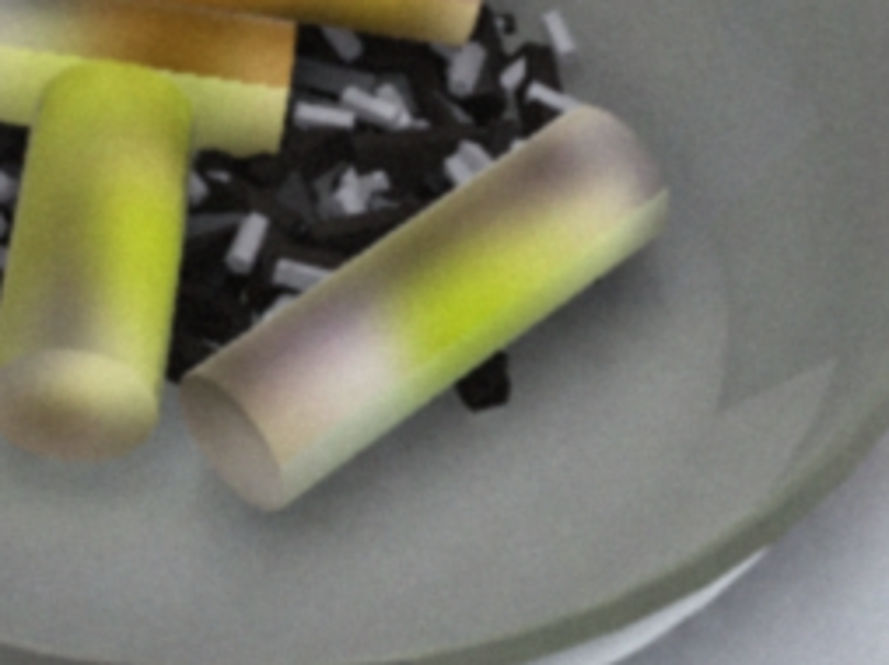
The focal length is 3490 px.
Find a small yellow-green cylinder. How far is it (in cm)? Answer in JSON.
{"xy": [96, 278], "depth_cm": 21.9}
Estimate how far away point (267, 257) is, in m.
0.23
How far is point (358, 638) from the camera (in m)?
0.22
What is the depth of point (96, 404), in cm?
21.9
